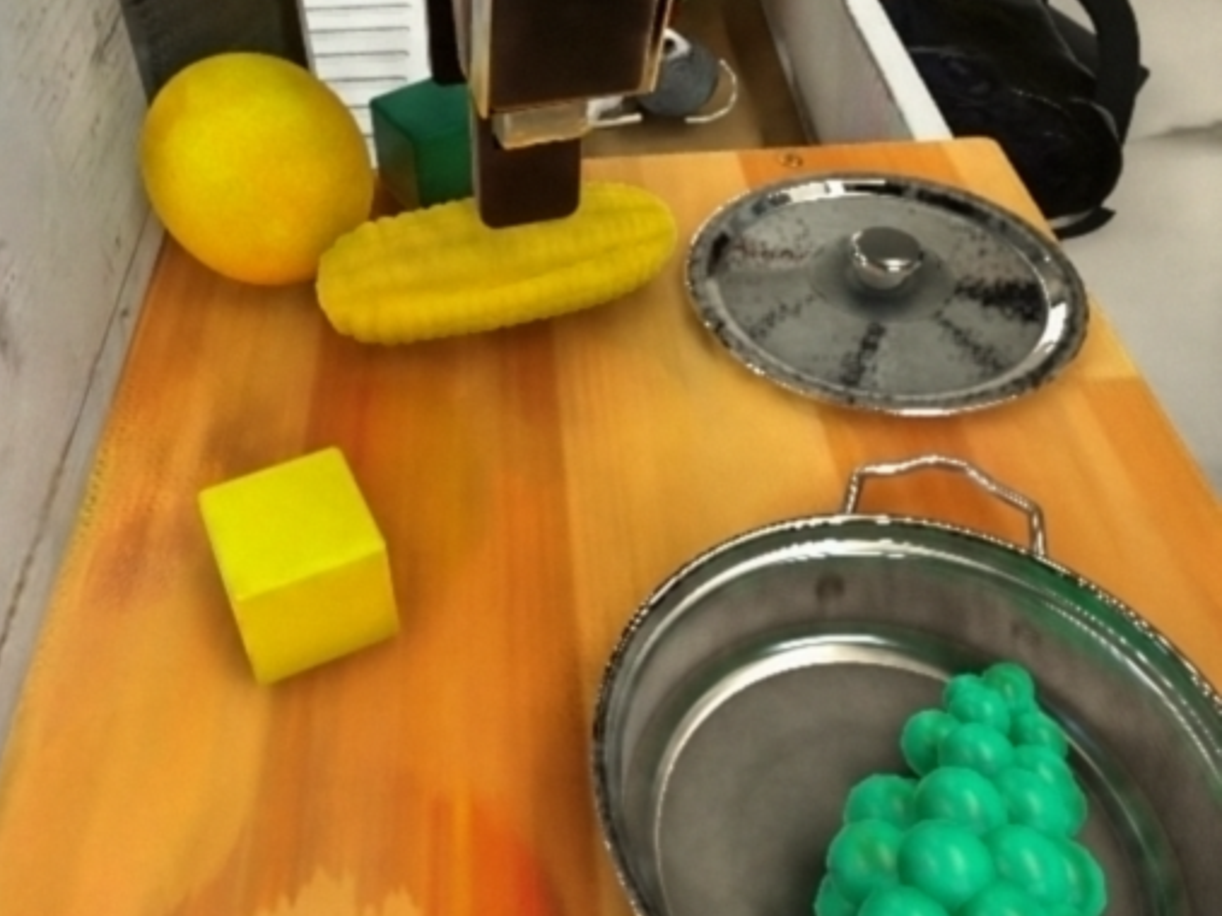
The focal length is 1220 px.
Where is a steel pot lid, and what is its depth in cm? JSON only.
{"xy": [897, 312], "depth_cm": 30.4}
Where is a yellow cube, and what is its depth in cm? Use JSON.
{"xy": [292, 548], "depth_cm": 22.8}
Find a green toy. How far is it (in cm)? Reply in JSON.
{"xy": [1001, 881], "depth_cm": 17.0}
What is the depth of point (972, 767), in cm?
18.8
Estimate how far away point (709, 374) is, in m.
0.298
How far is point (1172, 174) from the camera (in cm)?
130.1
